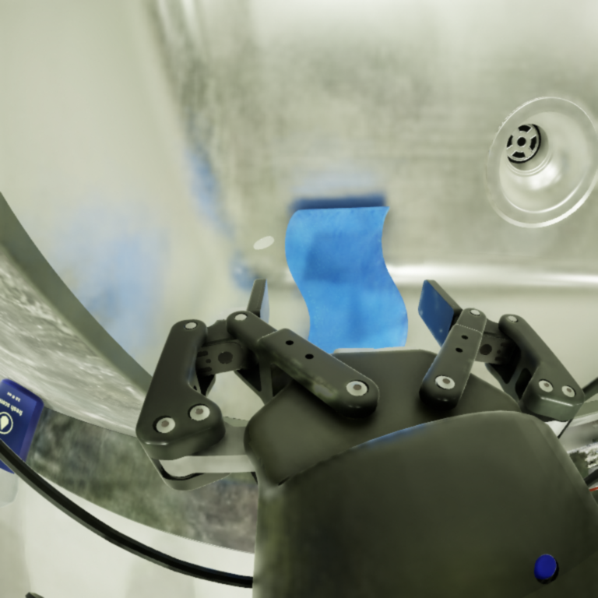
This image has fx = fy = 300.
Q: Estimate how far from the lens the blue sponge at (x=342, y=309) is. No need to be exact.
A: About 8 inches
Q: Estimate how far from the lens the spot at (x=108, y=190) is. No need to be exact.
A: About 4 inches
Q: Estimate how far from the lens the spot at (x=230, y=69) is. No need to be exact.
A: About 5 inches
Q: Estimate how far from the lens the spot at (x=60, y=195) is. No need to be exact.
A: About 3 inches
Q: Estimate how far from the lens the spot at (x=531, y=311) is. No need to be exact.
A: About 9 inches
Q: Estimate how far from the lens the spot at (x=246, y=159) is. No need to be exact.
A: About 7 inches
